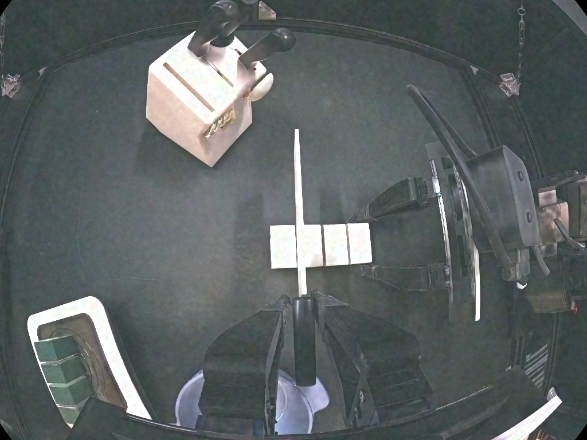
How far ahead of your fingertips is the white block @ (287, 239), counting only the way the gripper faces? 7.5 cm
Sideways adjustment for the white block @ (287, 239)? Left by 0.7 cm
